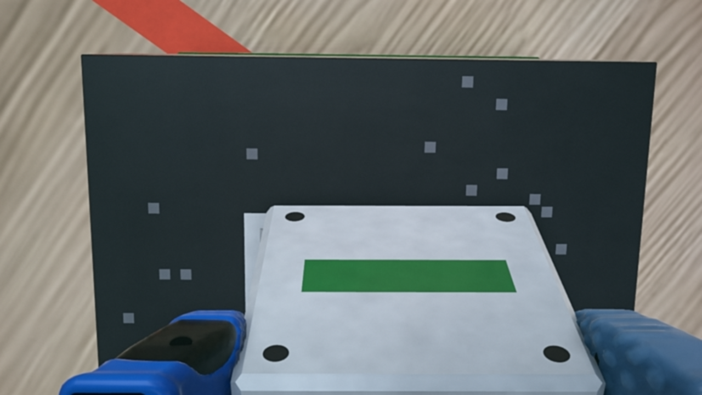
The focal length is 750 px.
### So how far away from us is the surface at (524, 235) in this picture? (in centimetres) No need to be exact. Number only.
13

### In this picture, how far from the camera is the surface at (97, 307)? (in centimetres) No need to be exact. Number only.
18

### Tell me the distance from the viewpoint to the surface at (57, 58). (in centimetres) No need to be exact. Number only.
28

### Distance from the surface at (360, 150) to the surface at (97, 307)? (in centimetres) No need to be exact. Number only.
7

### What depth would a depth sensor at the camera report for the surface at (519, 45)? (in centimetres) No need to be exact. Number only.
29

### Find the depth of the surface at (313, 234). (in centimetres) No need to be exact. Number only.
13

